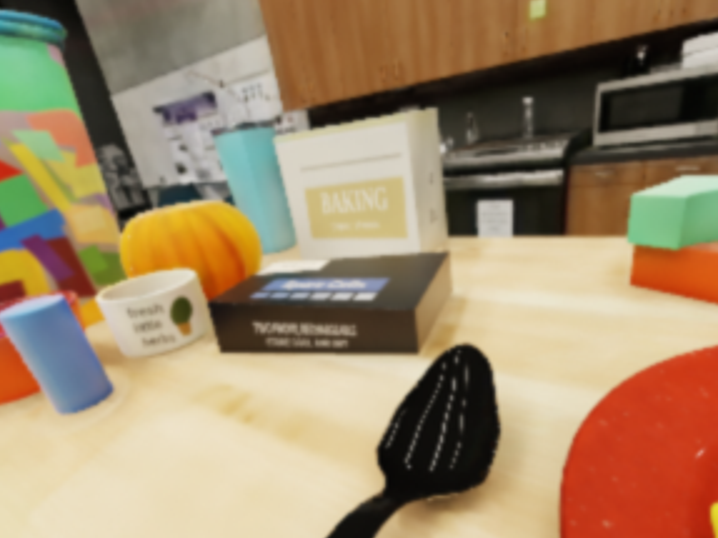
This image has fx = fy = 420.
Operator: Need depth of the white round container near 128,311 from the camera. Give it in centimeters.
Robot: 34
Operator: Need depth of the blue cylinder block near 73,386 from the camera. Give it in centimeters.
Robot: 29
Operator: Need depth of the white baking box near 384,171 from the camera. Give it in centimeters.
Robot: 46
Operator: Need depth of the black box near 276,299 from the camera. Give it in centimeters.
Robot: 32
